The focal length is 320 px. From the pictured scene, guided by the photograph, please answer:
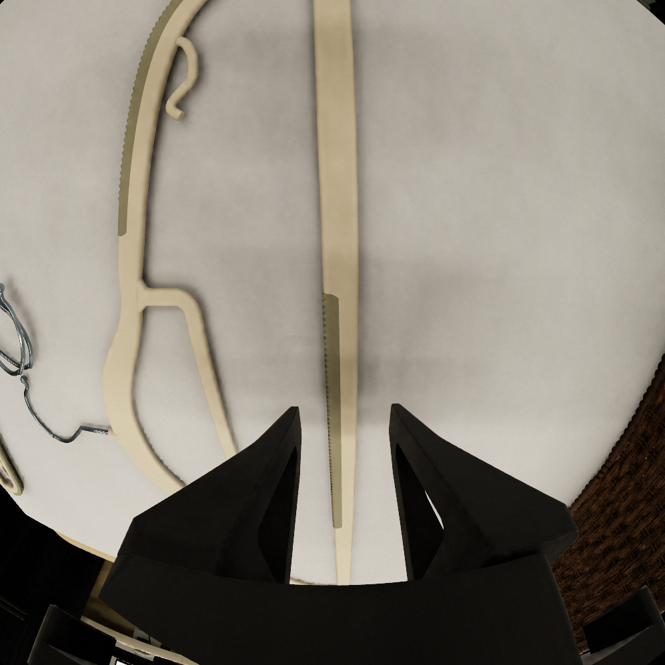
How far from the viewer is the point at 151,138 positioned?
0.081 metres

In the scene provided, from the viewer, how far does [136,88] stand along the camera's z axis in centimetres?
7.1

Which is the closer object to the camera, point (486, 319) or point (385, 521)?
point (486, 319)

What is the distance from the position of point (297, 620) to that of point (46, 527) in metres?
1.738

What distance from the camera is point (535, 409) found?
0.446 ft

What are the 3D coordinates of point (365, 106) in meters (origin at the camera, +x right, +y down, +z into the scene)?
(0.011, -0.071, 0.083)

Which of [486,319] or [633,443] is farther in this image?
[633,443]

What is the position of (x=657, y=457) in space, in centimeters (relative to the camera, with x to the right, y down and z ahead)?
(20.2, 7.8, 11.4)

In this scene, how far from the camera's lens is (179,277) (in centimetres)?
10.8

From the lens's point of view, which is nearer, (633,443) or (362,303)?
(362,303)

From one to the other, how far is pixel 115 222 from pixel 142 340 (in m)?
0.050

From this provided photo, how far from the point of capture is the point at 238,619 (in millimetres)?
30

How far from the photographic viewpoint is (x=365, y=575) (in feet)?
0.722

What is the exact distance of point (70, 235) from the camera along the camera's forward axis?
3.86 inches

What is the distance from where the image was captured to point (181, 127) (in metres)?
0.084

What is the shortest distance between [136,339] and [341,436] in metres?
0.096

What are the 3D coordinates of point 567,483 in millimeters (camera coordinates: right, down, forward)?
(171, 109, 170)

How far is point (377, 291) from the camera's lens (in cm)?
11.0

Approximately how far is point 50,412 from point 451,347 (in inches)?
9.11

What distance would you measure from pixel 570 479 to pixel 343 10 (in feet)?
0.934

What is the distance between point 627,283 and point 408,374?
119 mm
